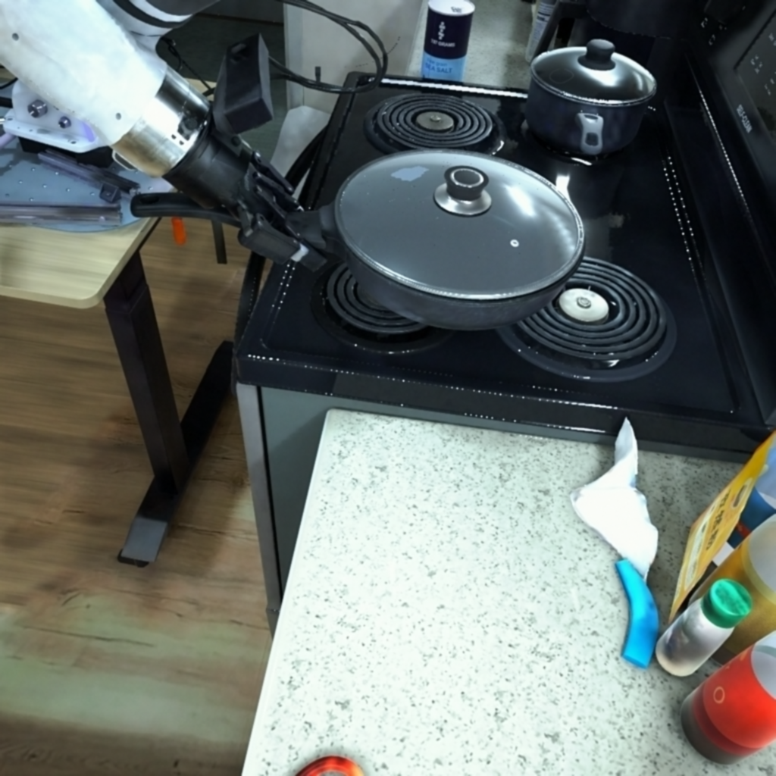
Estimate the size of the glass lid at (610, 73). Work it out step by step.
True size ≈ 19.0 cm
Opposite edges: (532, 61), (656, 81)
Size in the image = sqrt((656 - 532)^2 + (81 - 61)^2) = 126 px
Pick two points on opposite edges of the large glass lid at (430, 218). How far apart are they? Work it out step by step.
True size ≈ 26.4 cm
Opposite edges: (335, 203), (583, 244)
Size in the image = sqrt((583 - 335)^2 + (244 - 203)^2) = 251 px
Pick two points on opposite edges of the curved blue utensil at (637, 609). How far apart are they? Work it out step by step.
True size ≈ 9.2 cm
Opposite edges: (634, 569), (642, 668)
Size in the image = sqrt((642 - 634)^2 + (668 - 569)^2) = 99 px
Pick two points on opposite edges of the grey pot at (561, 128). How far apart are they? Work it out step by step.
True size ≈ 17.8 cm
Opposite edges: (525, 104), (639, 126)
Size in the image = sqrt((639 - 525)^2 + (126 - 104)^2) = 116 px
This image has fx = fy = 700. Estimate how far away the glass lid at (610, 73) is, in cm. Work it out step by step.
Depth = focal length * true size / size in the image = 700 * 19.0 / 126 = 105.6 cm
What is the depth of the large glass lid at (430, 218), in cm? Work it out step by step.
Depth = focal length * true size / size in the image = 700 * 26.4 / 251 = 73.6 cm
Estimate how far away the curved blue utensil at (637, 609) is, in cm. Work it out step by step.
Depth = focal length * true size / size in the image = 700 * 9.2 / 99 = 65.1 cm
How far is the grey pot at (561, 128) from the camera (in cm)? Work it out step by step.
Depth = focal length * true size / size in the image = 700 * 17.8 / 116 = 107.4 cm
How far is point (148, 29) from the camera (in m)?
0.583
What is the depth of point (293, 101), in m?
2.203
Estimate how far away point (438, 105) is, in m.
1.171
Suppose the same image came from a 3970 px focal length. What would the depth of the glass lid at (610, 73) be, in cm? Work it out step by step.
Depth = focal length * true size / size in the image = 3970 * 19.0 / 126 = 598.7 cm
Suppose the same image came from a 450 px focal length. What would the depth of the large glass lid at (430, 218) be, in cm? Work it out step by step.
Depth = focal length * true size / size in the image = 450 * 26.4 / 251 = 47.3 cm
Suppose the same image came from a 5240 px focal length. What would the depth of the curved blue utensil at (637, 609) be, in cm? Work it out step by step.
Depth = focal length * true size / size in the image = 5240 * 9.2 / 99 = 486.9 cm
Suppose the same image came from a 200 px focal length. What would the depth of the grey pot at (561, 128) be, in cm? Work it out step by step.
Depth = focal length * true size / size in the image = 200 * 17.8 / 116 = 30.7 cm
